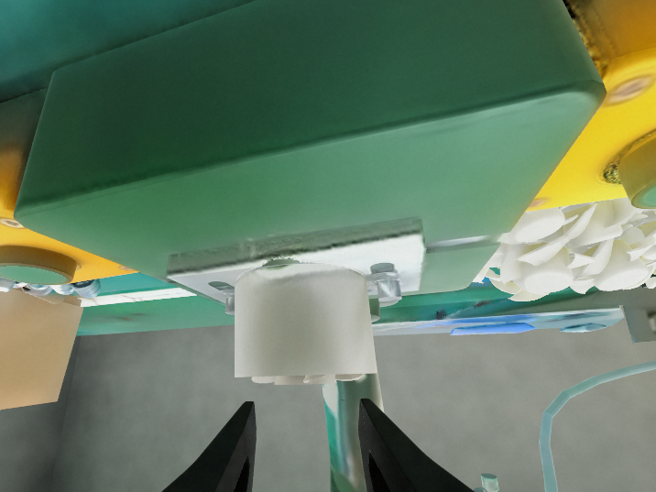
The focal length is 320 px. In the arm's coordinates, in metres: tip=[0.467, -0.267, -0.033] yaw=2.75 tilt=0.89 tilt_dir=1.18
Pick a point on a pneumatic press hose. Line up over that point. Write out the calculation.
Pneumatic press hose: pixel (551, 486)
Going straight down, the gripper lands at: (305, 341)
Error right in the picture ≈ 0.189 m
Error up in the picture ≈ -0.173 m
Picture right, in the arm's axes = (cos(yaw), sin(yaw)) = (cos(2.75), sin(2.75)) = (-0.924, 0.382)
Picture up, in the arm's axes = (-sin(yaw), cos(yaw)) = (-0.382, -0.924)
Move = error right × picture right + error up × picture up = 0.189 × (-0.924, 0.382) + (-0.173) × (-0.382, -0.924) = (-0.109, 0.232) m
Goal = tip + move = (0.467, -0.267) + (-0.109, 0.232) = (0.358, -0.035) m
Distance to move = √((-0.109)² + 0.232²) = 0.256 m
Lined up already (within 0.02 m)? 0.256 ≥ 0.02, so no
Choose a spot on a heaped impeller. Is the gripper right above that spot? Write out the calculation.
Heaped impeller: pixel (541, 269)
Going straight down, the gripper lands at: (305, 341)
Error right in the picture ≈ 0.138 m
Error up in the picture ≈ -0.058 m, after correcting for the viewing angle (in raw pixels, the point is above the landing spot)
Picture right, in the arm's axes = (cos(yaw), sin(yaw)) = (cos(2.75), sin(2.75)) = (-0.924, 0.382)
Picture up, in the arm's axes = (-sin(yaw), cos(yaw)) = (-0.382, -0.924)
Move = error right × picture right + error up × picture up = 0.138 × (-0.924, 0.382) + (-0.058) × (-0.382, -0.924) = (-0.105, 0.106) m
Goal = tip + move = (0.467, -0.267) + (-0.105, 0.106) = (0.362, -0.161) m
Distance to move = √((-0.105)² + 0.106²) = 0.149 m
Lined up (within 0.02 m)? 0.149 ≥ 0.02, so no
